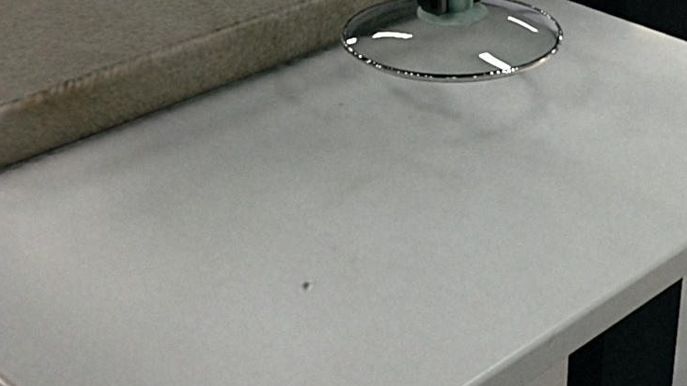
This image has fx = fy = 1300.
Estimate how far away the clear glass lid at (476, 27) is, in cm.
93.6
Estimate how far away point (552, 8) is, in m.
1.10
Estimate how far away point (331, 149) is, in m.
0.86
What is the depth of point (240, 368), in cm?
65.7
